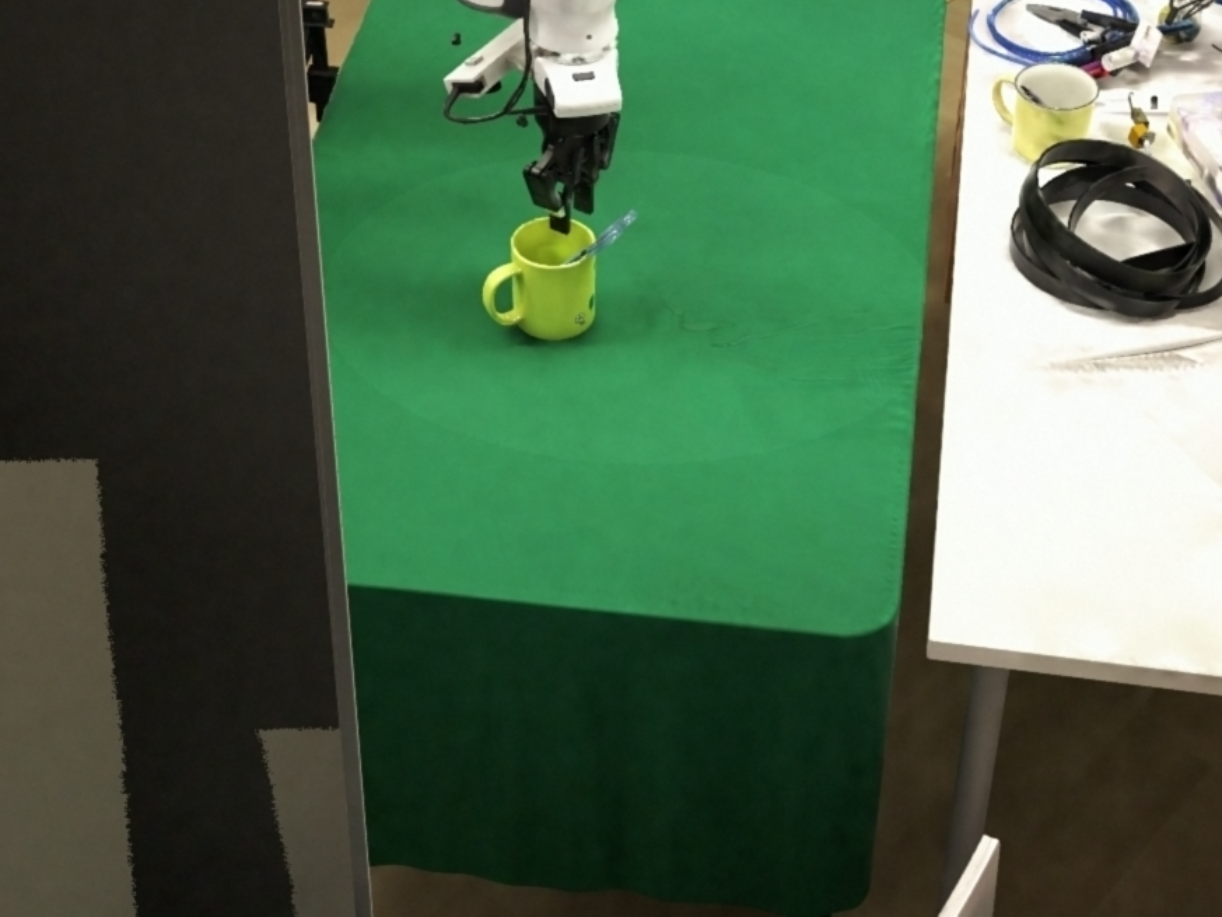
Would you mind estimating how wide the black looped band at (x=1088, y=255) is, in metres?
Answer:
0.22 meters
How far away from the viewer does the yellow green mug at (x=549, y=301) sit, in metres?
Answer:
2.53 meters
